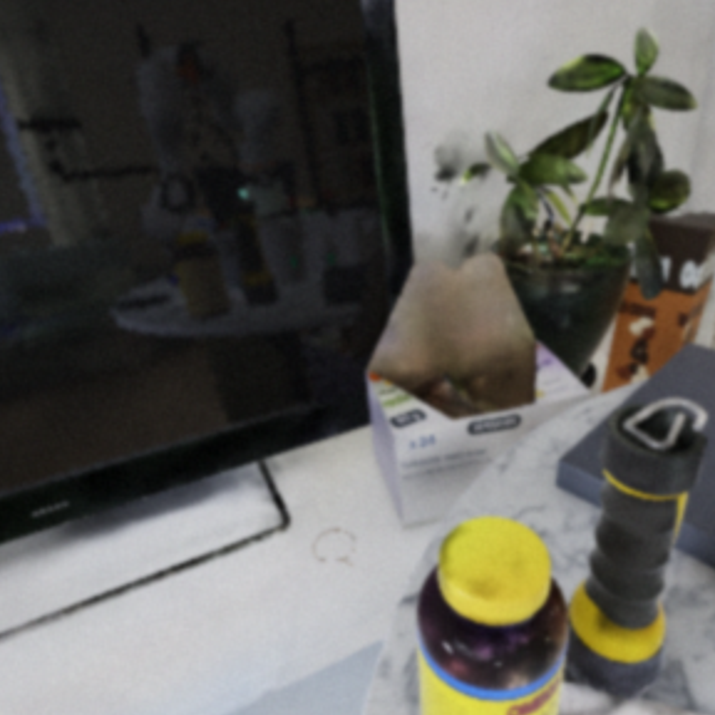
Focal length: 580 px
Report the depth value at point (363,140). Use cm.
69.4 cm

depth from camera for point (296,175)
Use cm.
68.0 cm

So how far away from us is the plant at (587,294) in this picture, in cm?
74.6 cm

How far from the plant at (587,294) is point (38,301), in cm?
63.7 cm

Between point (651,611) and point (115,383), which is at greater depth?
point (115,383)

